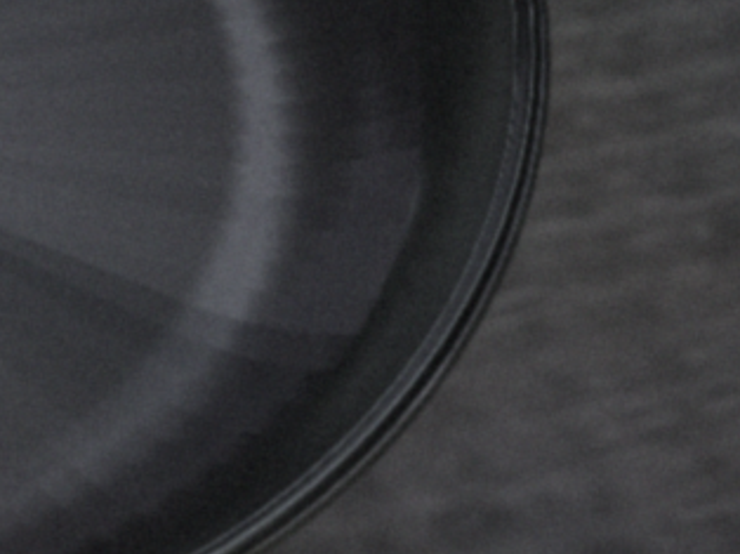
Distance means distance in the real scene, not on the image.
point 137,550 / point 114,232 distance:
0.036 metres
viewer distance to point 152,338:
0.519 metres
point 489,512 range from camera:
0.644 metres
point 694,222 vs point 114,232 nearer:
point 114,232
